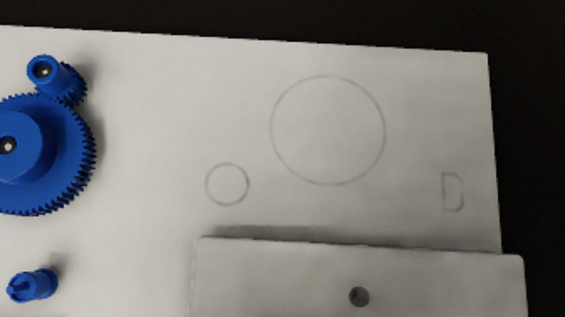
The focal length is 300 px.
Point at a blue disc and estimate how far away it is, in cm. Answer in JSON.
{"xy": [25, 175], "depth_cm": 13.4}
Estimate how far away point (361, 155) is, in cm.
15.6
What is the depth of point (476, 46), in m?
0.173
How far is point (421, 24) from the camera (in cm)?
17.5
